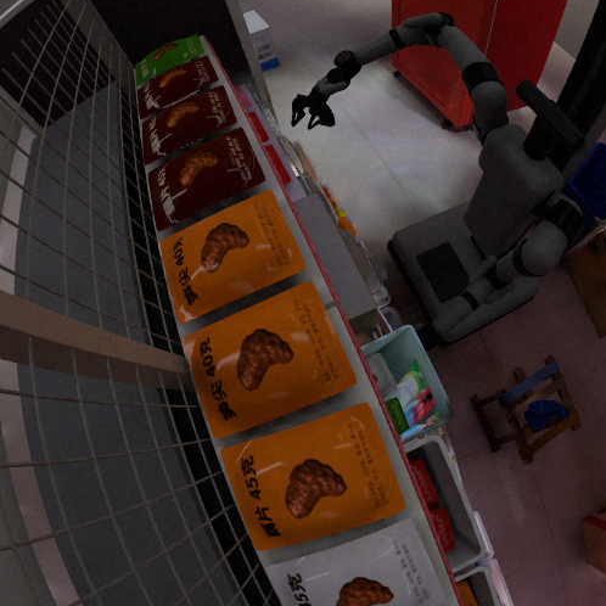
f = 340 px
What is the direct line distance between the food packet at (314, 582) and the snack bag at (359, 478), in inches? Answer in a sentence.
The segment joining the food packet at (314, 582) and the snack bag at (359, 478) has a length of 6.0 inches.

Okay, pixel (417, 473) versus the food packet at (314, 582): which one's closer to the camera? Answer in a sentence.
Of pixel (417, 473) and the food packet at (314, 582), the lower depth value goes to the food packet at (314, 582).

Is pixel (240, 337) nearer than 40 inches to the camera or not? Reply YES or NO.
YES

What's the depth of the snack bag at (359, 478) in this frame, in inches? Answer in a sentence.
The estimated depth of the snack bag at (359, 478) from the camera is 13.9 inches.

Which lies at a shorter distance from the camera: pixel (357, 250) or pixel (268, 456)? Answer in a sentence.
Of pixel (357, 250) and pixel (268, 456), the camera is closer to pixel (268, 456).

